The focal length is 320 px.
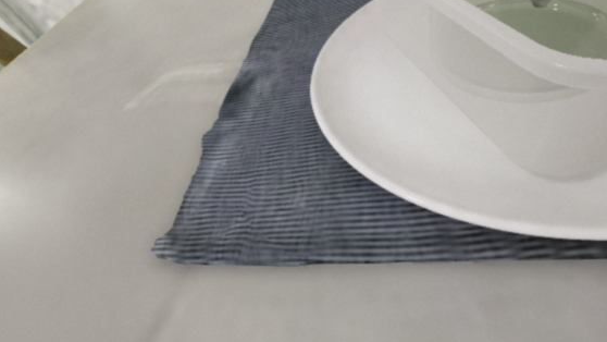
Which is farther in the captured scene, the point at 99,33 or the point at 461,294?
the point at 99,33

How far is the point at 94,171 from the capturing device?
0.697 ft

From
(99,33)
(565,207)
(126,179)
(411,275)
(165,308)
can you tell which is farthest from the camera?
(99,33)

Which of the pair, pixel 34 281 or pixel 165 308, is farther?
pixel 34 281

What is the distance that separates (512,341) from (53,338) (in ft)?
0.56

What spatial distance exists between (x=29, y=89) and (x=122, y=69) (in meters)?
0.10

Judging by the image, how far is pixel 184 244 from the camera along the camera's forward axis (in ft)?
0.48

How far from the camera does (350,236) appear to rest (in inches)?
4.88

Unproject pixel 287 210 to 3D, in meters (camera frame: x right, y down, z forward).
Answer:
(-0.006, 0.018, 0.143)

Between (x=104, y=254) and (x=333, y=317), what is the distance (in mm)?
116

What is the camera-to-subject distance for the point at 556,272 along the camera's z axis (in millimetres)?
94

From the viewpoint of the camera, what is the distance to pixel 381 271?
4.51 inches

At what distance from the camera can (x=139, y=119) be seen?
23.8 centimetres

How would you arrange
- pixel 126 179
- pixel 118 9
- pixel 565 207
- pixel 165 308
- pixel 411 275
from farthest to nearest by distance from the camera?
pixel 118 9, pixel 126 179, pixel 165 308, pixel 411 275, pixel 565 207

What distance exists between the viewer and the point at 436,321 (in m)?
0.10

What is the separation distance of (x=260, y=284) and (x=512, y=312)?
0.09m

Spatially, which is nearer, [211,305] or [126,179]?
[211,305]

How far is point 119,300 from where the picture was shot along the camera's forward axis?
0.476ft

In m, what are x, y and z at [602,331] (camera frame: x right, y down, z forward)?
(0.088, 0.047, 0.081)

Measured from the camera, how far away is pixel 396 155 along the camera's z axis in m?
0.12

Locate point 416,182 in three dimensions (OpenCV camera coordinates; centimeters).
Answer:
(4.0, 0.4, 10.7)

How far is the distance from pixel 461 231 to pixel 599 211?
0.136 ft

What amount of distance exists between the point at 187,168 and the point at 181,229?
0.04 m
